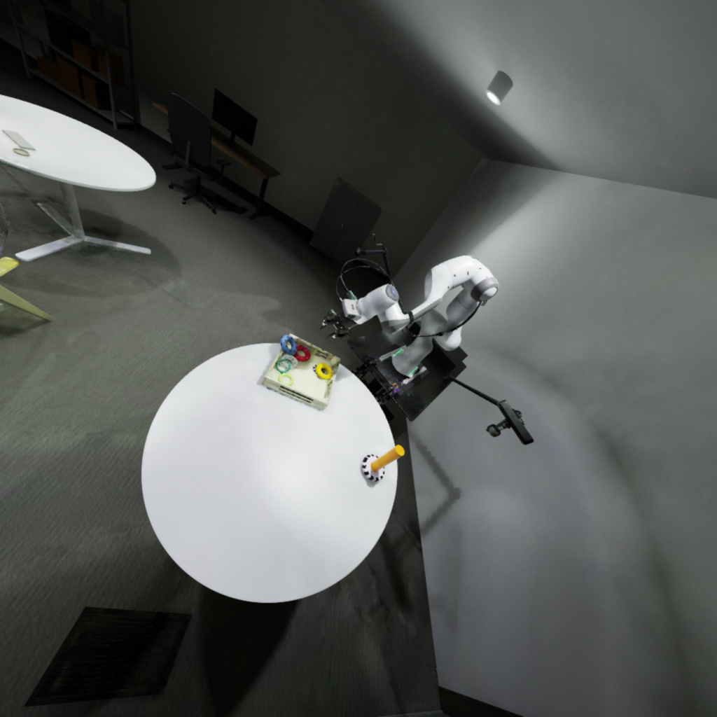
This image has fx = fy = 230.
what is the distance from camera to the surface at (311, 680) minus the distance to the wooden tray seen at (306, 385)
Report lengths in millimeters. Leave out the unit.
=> 169
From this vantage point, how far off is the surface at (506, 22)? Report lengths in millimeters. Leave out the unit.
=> 1227
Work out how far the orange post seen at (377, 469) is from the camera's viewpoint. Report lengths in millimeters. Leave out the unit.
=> 902
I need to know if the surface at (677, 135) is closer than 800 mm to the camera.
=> No.
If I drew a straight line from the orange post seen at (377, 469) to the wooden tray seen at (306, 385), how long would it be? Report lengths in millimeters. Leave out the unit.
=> 458
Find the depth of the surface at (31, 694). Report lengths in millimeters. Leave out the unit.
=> 847
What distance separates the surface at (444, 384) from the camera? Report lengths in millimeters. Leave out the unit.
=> 1688
